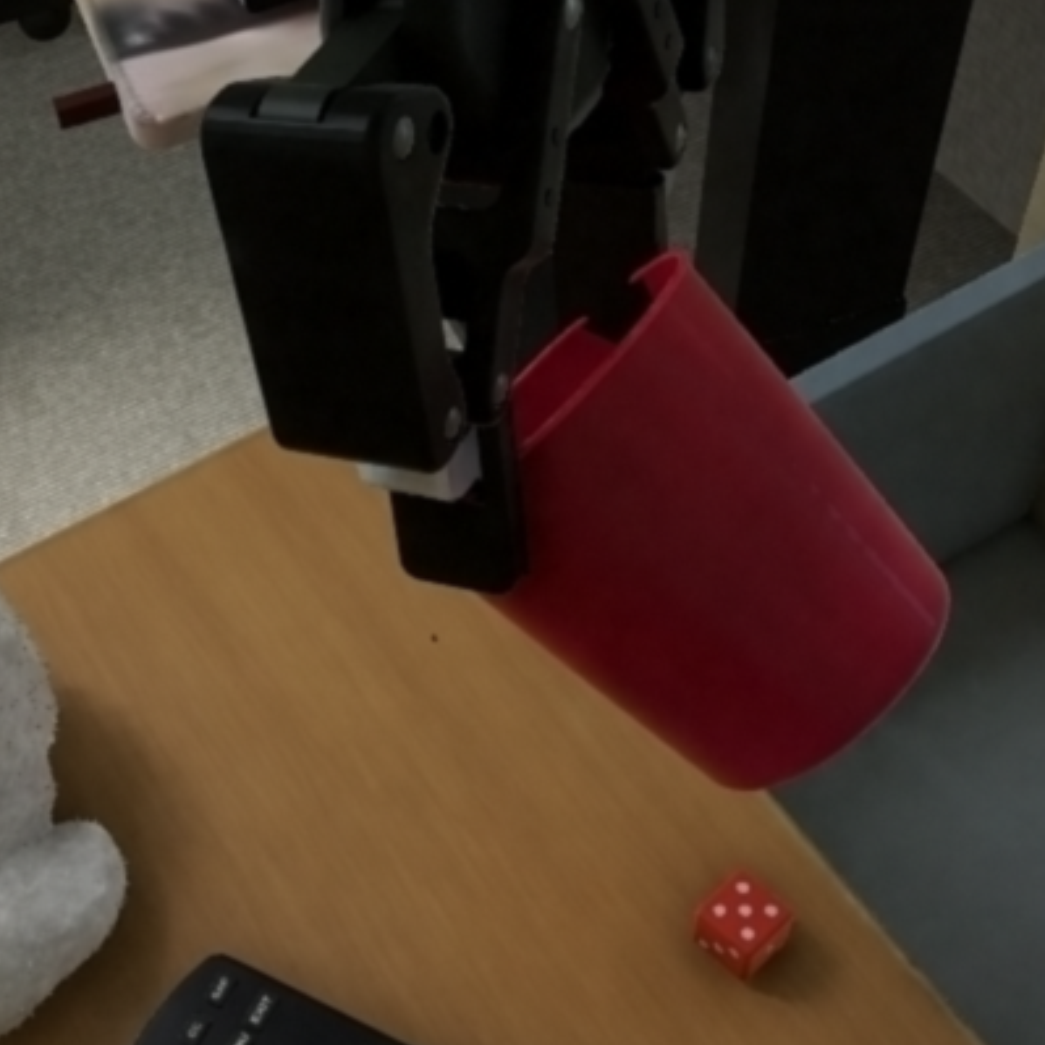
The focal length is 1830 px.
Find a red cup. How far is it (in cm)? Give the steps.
Location: (737, 525)
Opposite edges: (555, 658), (832, 436)
Size in the image = √((832 - 555)² + (658 - 436)²) = 355 px
Physical size ≈ 6.2 cm
Distance from the camera = focal length · physical size / size in the image = 1830 · 6.2 / 355 = 32.0 cm
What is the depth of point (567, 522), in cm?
30.8
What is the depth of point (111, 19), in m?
0.685
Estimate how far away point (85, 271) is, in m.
1.646
